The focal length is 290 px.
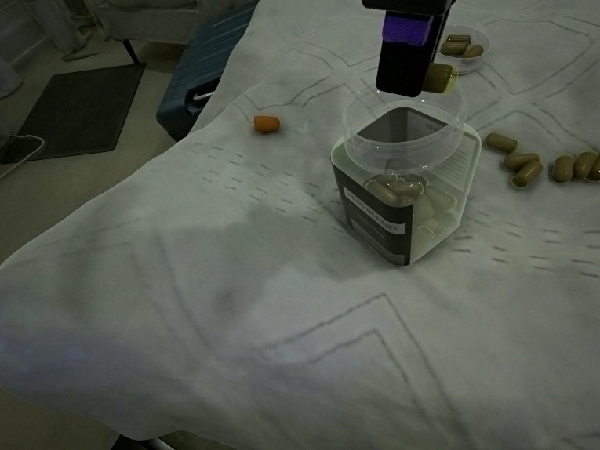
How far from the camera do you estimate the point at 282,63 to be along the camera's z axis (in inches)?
15.31

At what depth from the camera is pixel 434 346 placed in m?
0.173

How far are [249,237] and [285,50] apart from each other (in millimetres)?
322

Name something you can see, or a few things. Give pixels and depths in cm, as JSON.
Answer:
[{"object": "clear jar", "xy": [404, 146], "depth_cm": 13.6}, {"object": "capsule", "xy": [435, 75], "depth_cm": 13.0}]

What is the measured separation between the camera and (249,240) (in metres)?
0.217

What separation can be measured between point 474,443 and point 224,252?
19.8 cm

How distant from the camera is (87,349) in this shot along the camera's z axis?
18.1cm

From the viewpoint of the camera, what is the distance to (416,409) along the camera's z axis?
0.577ft

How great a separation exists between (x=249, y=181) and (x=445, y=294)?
0.182m

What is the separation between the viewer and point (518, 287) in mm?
188

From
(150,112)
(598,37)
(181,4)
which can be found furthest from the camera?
(150,112)

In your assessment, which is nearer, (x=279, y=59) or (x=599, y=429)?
(x=599, y=429)

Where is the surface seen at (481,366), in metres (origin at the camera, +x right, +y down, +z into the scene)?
(0.108, 0.084, 0.170)

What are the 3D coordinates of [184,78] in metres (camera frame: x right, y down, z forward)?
(-0.420, -0.533, 1.037)

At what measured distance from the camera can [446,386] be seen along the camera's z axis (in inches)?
6.60

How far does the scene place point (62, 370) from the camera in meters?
0.186

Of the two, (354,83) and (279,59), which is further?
(279,59)

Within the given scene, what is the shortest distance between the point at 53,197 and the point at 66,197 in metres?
0.060
